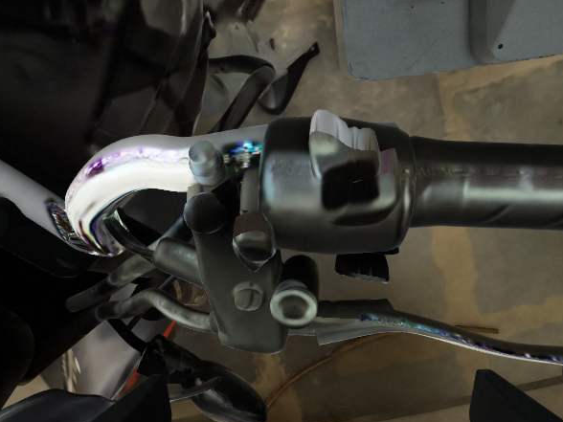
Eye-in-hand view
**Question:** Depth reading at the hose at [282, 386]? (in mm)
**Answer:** 1581 mm.

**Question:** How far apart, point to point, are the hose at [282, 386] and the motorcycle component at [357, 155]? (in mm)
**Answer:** 1549 mm.

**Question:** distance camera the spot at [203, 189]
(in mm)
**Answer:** 189 mm.

